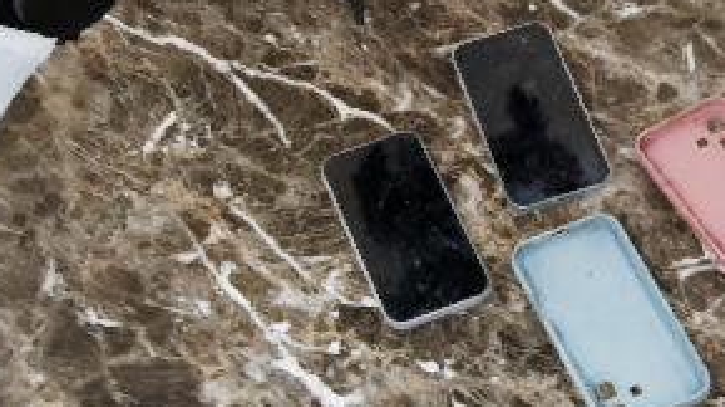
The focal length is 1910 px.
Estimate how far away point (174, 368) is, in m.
1.208
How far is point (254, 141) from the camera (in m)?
1.306
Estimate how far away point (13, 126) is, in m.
1.340
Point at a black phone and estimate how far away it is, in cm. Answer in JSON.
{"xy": [382, 192], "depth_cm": 125.7}
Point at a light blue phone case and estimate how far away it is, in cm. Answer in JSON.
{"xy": [588, 312], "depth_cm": 119.1}
